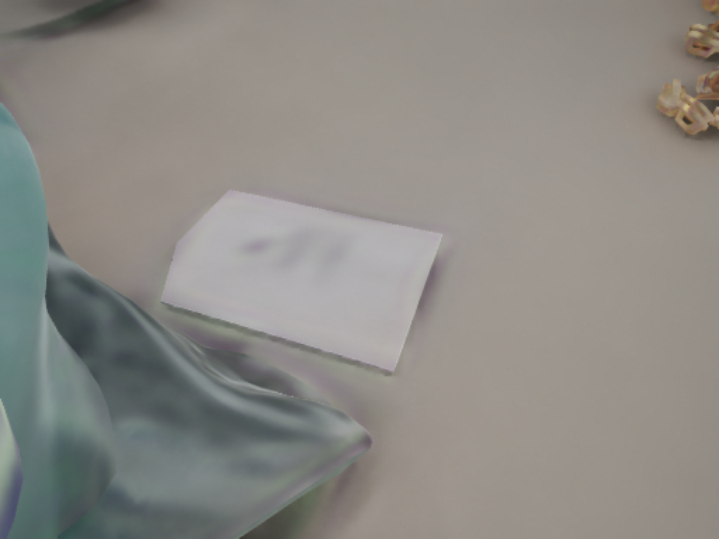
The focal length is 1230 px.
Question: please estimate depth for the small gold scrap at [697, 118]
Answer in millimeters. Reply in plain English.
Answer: The estimated depth of the small gold scrap at [697, 118] from the camera is 381 millimetres.

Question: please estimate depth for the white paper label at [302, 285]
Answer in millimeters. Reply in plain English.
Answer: The estimated depth of the white paper label at [302, 285] from the camera is 325 millimetres.

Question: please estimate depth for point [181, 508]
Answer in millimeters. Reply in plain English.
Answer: The estimated depth of point [181, 508] from the camera is 237 millimetres.

